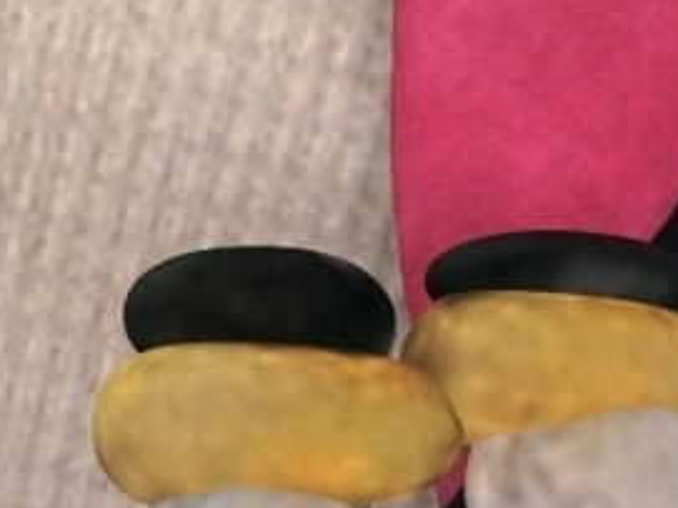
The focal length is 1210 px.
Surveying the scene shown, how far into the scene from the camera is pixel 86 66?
0.252m

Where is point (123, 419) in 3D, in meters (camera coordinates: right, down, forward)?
(-0.022, 0.017, 0.128)

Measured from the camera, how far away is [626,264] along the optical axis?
12.9cm

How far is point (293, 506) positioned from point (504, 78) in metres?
0.108

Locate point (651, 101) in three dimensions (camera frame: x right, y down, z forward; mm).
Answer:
(55, -27, 209)

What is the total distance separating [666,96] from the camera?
0.207 meters

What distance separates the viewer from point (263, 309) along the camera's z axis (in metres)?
0.129

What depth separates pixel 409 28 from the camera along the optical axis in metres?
0.205

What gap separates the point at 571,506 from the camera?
0.121 meters

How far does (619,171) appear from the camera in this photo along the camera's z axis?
20.9 cm

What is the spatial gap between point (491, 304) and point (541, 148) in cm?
8.9

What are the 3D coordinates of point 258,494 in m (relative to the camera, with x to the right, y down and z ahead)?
(-0.008, 0.024, 0.123)

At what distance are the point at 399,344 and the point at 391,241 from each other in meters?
0.023

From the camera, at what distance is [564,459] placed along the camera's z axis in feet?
0.405

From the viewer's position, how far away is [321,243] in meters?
0.256

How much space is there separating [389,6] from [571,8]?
0.049 metres
